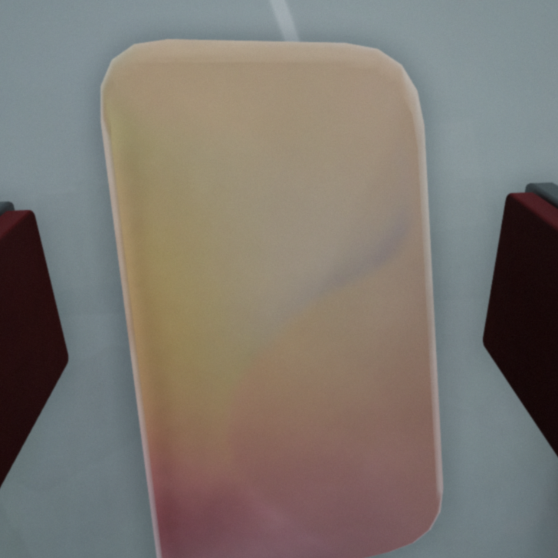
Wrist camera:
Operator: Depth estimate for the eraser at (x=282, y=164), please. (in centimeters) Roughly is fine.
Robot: 6 cm
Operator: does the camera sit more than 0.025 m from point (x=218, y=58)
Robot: Yes
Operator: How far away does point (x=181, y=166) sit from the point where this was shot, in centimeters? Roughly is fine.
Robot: 6 cm
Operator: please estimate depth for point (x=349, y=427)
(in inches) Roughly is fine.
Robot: 3 in
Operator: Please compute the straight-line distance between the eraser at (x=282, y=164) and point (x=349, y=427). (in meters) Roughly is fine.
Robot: 0.04 m
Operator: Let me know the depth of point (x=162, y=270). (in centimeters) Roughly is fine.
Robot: 7 cm
